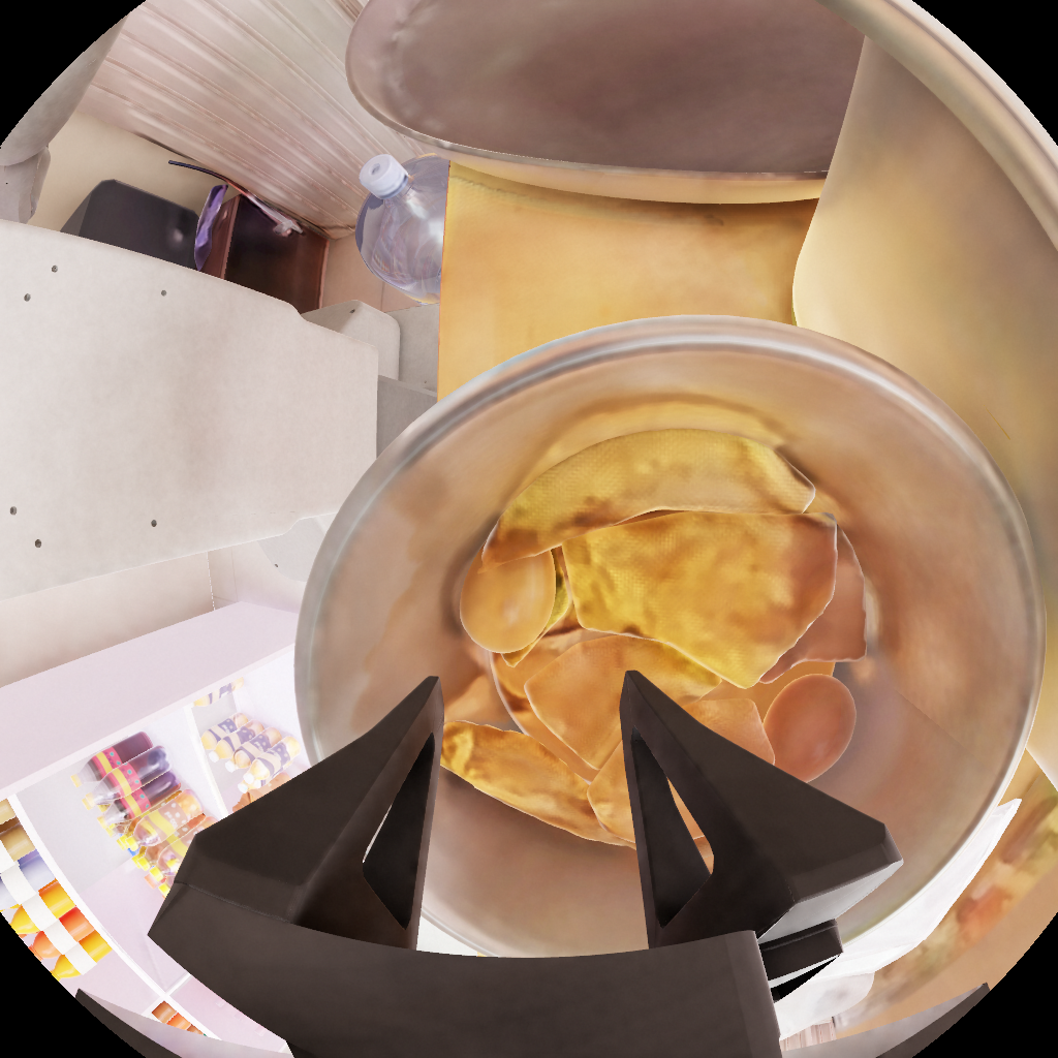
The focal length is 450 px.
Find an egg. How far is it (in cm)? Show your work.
Pixel: (521, 603)
Endpoints: (460, 593), (553, 605)
Size in pixels = sqrt((553 - 460)**2 + (605 - 593)**2) = 94 px
True size ~ 3.5 cm
Distance = focal length * true size / size in pixels = 450 * 3.5 / 94 = 16.8 cm
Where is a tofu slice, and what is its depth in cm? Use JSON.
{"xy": [728, 472], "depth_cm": 13.0}
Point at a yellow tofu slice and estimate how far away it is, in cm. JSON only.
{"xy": [729, 581], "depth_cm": 13.3}
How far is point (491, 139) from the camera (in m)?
0.16
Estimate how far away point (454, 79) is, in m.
0.16
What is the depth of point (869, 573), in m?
0.13
